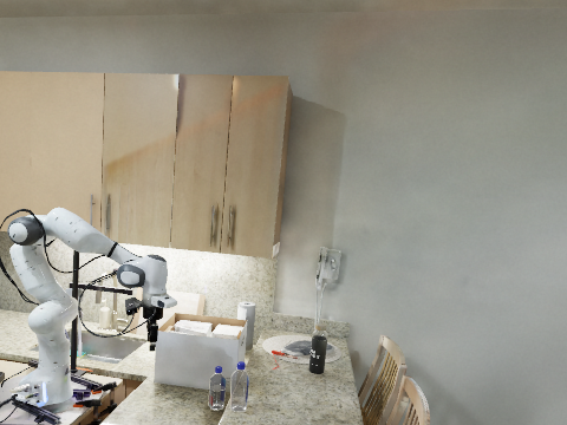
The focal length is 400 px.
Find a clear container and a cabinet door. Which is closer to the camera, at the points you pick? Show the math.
Clear container: pixel (240, 376), depth ≈ 143.4 cm
Cabinet door: pixel (191, 233), depth ≈ 216.0 cm
Comparison: 143.4 < 216.0
Answer: clear container
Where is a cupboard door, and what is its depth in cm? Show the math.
Pixel: (148, 146)
Edges: (133, 244), (142, 73)
Apparent size = sqrt((142 - 133)^2 + (244 - 73)^2) = 171 px
Physical size ≈ 90.4 cm
Depth = focal length * physical size / apparent size = 400 * 90.4 / 171 = 211.5 cm
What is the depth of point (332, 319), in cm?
240.3
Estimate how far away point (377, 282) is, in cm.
232.2
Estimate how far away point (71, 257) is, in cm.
267.4
